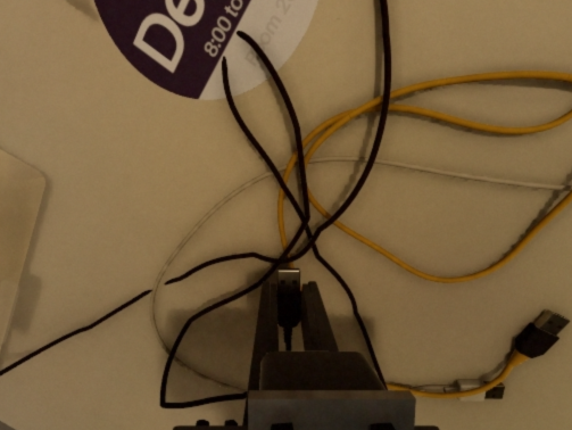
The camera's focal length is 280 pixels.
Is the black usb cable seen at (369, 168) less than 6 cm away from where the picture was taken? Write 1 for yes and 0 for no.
0
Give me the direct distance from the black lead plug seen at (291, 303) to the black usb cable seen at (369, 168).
8.0 cm
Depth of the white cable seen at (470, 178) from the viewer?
16.2 cm
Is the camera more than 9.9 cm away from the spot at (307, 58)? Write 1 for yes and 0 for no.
1
